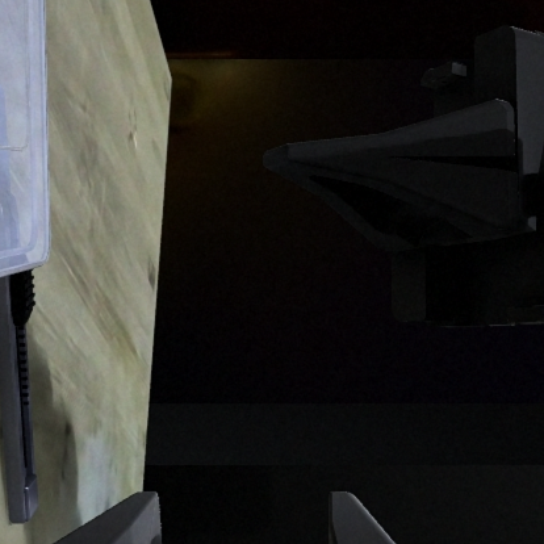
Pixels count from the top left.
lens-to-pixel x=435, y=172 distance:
305 mm
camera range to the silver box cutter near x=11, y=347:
430 mm
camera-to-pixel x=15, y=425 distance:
437 mm
